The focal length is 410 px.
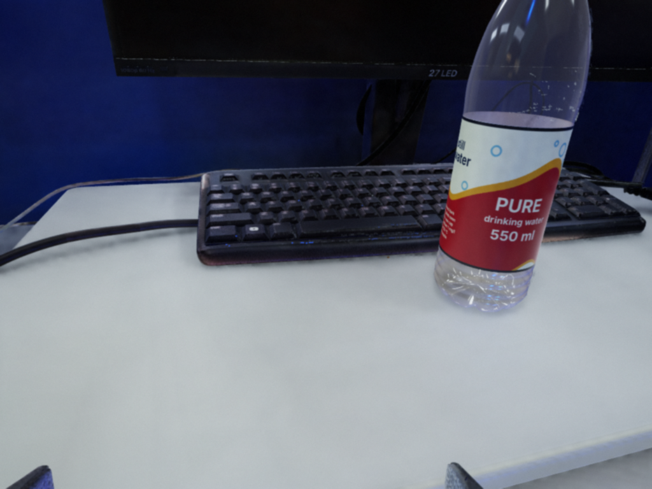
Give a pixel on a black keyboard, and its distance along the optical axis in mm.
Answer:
(227,226), 340 mm

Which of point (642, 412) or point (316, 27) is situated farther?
point (316, 27)

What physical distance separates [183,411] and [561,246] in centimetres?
35.6

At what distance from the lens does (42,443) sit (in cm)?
18.0

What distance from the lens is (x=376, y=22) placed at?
0.382 metres

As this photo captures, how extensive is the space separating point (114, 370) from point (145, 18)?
0.930 feet

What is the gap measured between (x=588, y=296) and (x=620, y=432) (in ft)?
0.439

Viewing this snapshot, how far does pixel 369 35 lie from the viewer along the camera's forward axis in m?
0.385

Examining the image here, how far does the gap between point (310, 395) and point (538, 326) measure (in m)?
0.163

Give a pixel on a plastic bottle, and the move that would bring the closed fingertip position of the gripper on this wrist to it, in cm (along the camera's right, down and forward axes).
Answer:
(532, 111), offset (12.7, -12.6, 12.3)

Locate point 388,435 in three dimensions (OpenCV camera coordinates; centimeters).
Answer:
(2.9, 8.9, 19.0)

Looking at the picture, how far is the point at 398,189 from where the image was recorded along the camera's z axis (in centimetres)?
41.8

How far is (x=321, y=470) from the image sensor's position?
172 millimetres

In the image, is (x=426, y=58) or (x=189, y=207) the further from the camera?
(x=189, y=207)

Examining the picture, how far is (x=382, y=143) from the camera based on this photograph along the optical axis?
19.97 inches

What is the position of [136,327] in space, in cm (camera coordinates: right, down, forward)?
(-11.9, 5.2, 25.5)

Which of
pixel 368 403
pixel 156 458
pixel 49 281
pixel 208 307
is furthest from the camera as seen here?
pixel 49 281

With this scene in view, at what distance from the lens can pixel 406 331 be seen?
26.0 cm

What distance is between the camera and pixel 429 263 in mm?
344
